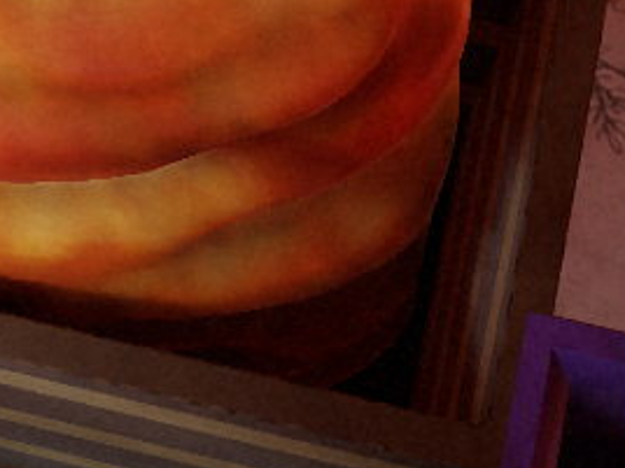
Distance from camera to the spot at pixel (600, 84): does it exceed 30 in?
No
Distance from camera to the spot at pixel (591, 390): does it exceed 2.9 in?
Yes
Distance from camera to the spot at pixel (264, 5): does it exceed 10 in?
No
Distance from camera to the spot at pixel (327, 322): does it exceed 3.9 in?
Yes
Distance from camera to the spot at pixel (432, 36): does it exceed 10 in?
No
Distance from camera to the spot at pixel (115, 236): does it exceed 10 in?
No
